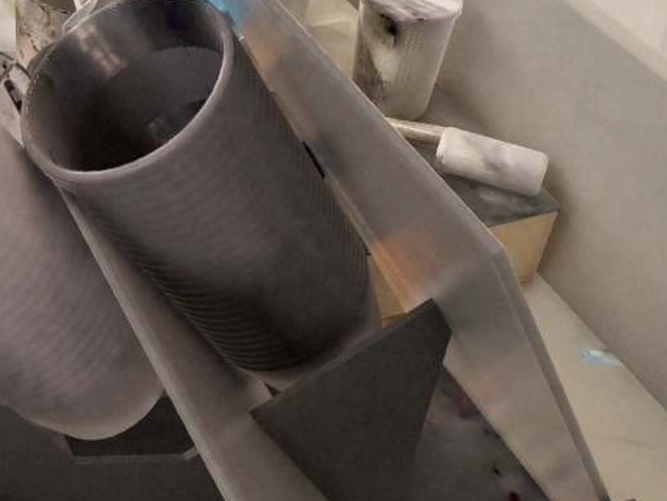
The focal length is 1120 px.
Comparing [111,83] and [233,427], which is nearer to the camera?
[233,427]

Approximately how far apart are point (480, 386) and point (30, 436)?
21.8cm

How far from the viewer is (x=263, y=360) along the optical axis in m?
0.49

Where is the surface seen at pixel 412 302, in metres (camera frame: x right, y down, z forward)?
(0.040, 0.026, 0.566)

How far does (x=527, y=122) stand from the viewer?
715mm

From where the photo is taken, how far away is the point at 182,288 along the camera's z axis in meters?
0.44

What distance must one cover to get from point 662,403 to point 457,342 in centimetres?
22.7

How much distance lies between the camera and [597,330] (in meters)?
0.70

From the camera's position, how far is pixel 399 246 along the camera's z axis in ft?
1.47

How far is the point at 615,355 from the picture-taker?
68.7 cm

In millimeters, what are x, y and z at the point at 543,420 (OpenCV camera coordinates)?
(72, 58, 387)

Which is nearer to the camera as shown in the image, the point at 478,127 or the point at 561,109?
the point at 561,109

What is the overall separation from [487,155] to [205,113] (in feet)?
1.10

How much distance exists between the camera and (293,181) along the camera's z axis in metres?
0.43

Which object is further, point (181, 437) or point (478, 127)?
point (478, 127)

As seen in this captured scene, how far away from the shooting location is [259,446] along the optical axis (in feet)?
1.35

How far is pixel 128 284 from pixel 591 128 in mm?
375
